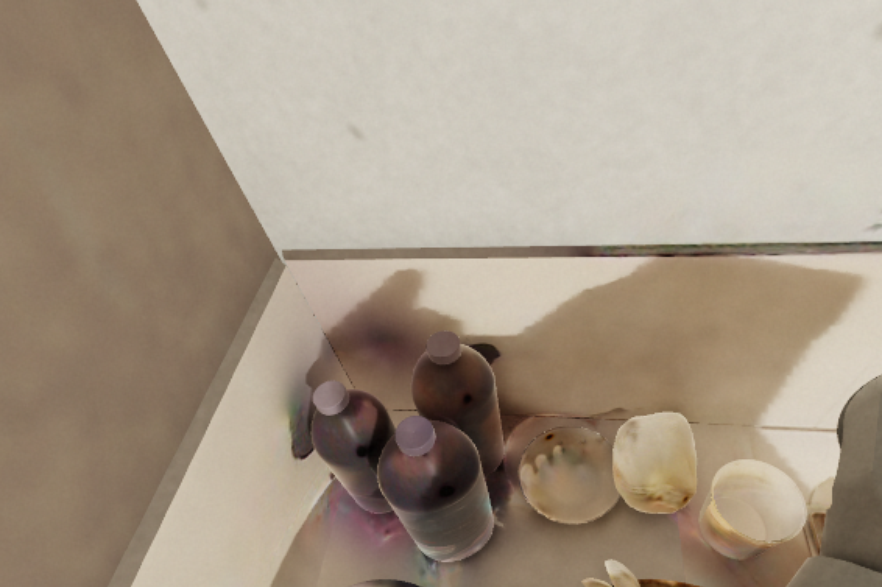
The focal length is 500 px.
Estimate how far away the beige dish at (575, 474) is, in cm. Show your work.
True size ~ 16.9 cm
Edge pixels: (561, 426), (574, 524)
Apparent size = sqrt((574 - 561)**2 + (524 - 426)**2) = 99 px
Depth = focal length * true size / apparent size = 500 * 16.9 / 99 = 85.4 cm
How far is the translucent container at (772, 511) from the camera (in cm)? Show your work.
True size ~ 15.1 cm
Edge pixels: (730, 557), (776, 467)
Apparent size = sqrt((776 - 730)**2 + (557 - 467)**2) = 101 px
Depth = focal length * true size / apparent size = 500 * 15.1 / 101 = 74.8 cm
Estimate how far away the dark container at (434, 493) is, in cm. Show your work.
True size ~ 12.3 cm
Edge pixels: (394, 509), (484, 475)
Apparent size = sqrt((484 - 394)**2 + (509 - 475)**2) = 96 px
Depth = focal length * true size / apparent size = 500 * 12.3 / 96 = 64.1 cm
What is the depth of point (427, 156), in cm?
54.3
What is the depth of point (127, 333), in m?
0.451
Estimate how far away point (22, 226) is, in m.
0.361
